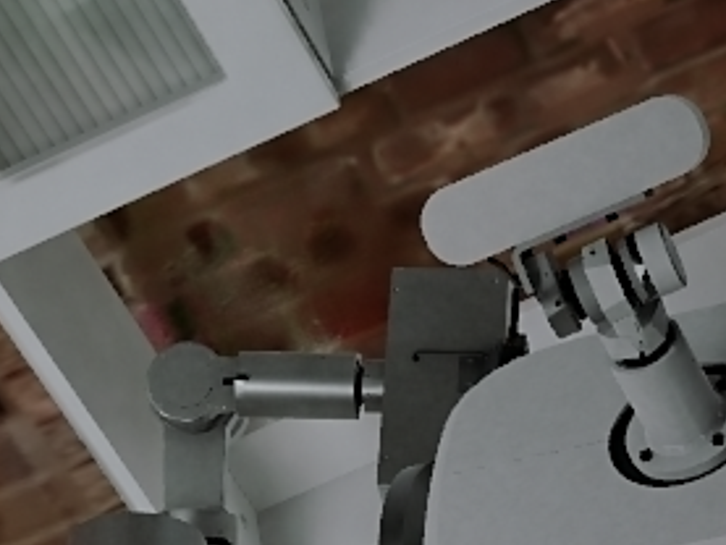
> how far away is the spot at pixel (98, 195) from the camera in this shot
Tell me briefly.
Estimated at 2.79 meters.
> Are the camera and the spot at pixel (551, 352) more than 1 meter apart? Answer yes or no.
yes
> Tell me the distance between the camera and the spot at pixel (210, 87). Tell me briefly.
Roughly 2.75 meters from the viewpoint.
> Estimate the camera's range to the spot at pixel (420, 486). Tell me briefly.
Maybe 2.24 meters.
